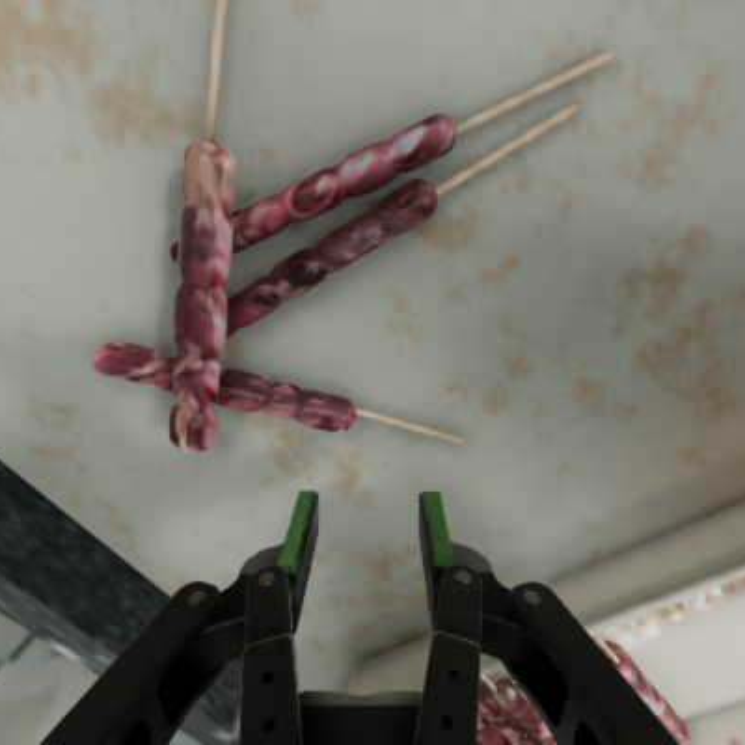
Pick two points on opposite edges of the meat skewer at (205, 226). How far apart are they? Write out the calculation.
True span: about 2.2 cm
Edge pixels: (179, 224), (232, 228)
Span in pixels = sqrt((232 - 179)^2 + (228 - 224)^2) = 53 px
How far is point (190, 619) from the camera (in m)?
0.099
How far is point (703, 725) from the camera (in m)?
0.341
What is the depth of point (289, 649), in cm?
8.8
